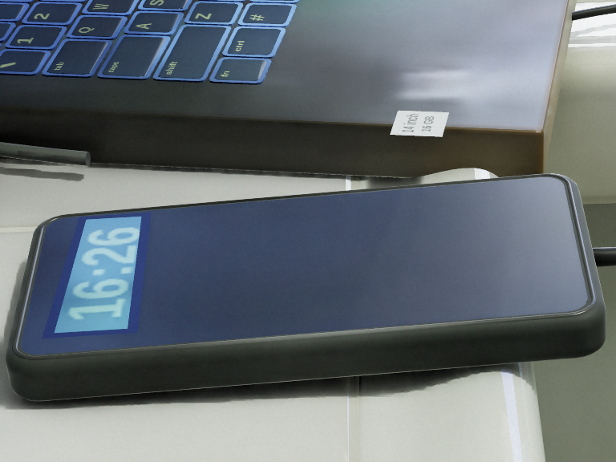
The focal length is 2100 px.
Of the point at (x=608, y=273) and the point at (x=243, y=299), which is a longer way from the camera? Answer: point at (x=608, y=273)
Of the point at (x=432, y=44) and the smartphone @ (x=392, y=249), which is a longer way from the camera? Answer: point at (x=432, y=44)
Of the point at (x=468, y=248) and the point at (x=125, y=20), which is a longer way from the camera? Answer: point at (x=125, y=20)
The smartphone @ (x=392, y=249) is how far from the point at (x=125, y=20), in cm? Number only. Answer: 17.8
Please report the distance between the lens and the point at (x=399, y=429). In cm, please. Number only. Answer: 54.1
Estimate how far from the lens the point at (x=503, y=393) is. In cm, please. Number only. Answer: 54.3
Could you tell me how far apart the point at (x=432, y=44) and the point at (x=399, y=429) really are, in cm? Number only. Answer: 18.9
